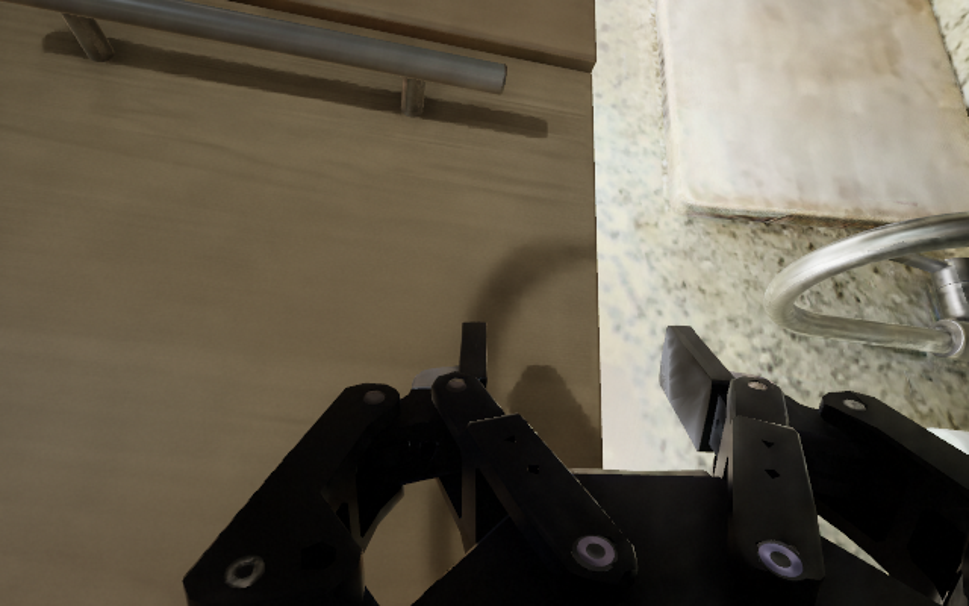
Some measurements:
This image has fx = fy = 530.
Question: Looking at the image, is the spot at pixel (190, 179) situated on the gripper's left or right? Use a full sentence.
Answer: From the hand's current position, the spot at pixel (190, 179) is to the left.

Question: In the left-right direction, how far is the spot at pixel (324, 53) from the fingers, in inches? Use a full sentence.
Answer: Seen from the wrist camera, the spot at pixel (324, 53) is offset from the fingertips by 3.6 in to the left.

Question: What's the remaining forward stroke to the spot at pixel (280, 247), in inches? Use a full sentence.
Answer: The spot at pixel (280, 247) lies ahead of the gripper tips, along the gripper axis, by 1.5 in.

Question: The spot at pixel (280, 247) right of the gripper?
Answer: no

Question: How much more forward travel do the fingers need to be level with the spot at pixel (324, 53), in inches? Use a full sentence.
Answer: Counting only the direction the gripper points, the spot at pixel (324, 53) is ahead of the jaw tips by 2.7 in.

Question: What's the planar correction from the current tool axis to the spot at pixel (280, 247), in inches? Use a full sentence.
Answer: It's 4.2 in to the left and 0.9 in up in the gripper's frame.

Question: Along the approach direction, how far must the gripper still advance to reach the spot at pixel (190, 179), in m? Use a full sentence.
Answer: The approach depth from the fingertips to the spot at pixel (190, 179) is about 0.051 m.

